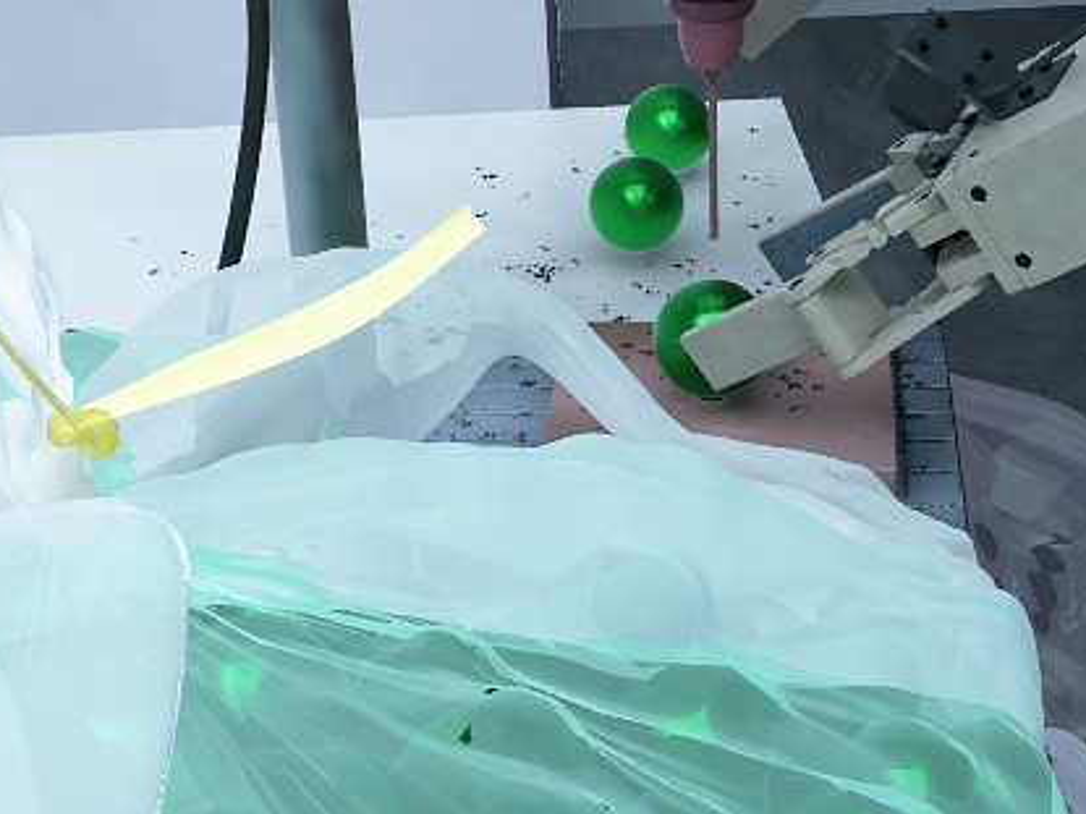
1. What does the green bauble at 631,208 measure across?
Roughly 3.8 centimeters
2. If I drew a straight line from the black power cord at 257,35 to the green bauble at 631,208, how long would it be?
Roughly 31.8 centimeters
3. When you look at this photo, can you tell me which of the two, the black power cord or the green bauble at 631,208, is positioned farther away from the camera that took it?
The green bauble
